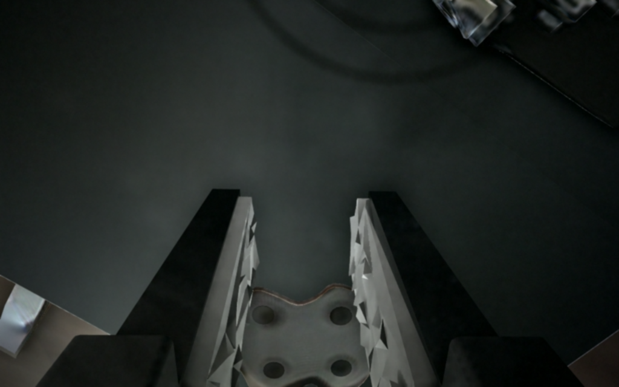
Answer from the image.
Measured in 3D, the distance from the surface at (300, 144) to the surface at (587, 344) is 3.3 inches.
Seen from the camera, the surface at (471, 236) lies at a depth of 3.9 inches.
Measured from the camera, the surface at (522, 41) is 3.1 inches away.
